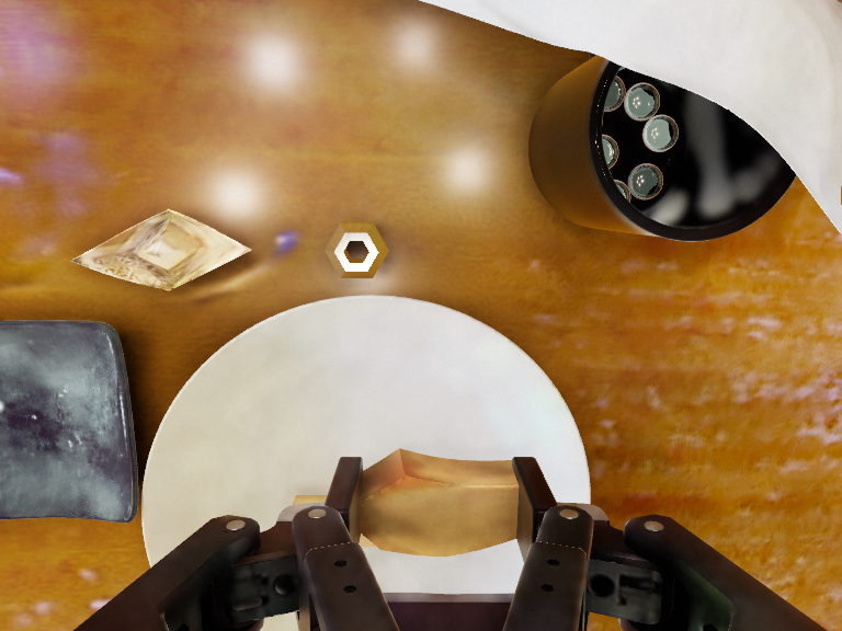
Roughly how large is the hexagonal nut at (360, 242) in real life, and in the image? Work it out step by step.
True size ≈ 2.9 cm
Edges: (341, 277), (373, 222)
Size in the image = √((373 - 341)² + (277 - 222)²) = 64 px
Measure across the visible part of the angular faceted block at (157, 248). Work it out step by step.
True size ≈ 3.3 cm
Edges: (143, 220), (176, 287)
Size in the image = √((176 - 143)² + (287 - 220)²) = 75 px
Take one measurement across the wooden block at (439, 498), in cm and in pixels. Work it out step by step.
True size ≈ 2.9 cm
Edges: (433, 556), (444, 458)
Size in the image = √((444 - 433)² + (556 - 458)²) = 99 px
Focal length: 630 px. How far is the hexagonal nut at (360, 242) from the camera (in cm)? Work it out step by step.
Depth = focal length · true size / size in the image = 630 · 2.9 / 64 = 28.5 cm
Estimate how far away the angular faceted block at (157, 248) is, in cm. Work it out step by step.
Depth = focal length · true size / size in the image = 630 · 3.3 / 75 = 27.7 cm
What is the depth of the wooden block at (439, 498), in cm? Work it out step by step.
Depth = focal length · true size / size in the image = 630 · 2.9 / 99 = 18.5 cm
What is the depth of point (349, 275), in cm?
29.5
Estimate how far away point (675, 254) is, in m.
0.327
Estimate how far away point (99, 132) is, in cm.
29.4
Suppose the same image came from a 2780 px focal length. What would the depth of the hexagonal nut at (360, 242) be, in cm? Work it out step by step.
Depth = focal length · true size / size in the image = 2780 · 2.9 / 64 = 126.0 cm
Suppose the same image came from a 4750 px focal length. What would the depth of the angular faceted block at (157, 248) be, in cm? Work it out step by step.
Depth = focal length · true size / size in the image = 4750 · 3.3 / 75 = 209.0 cm
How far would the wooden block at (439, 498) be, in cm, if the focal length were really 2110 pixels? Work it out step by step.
Depth = focal length · true size / size in the image = 2110 · 2.9 / 99 = 61.8 cm
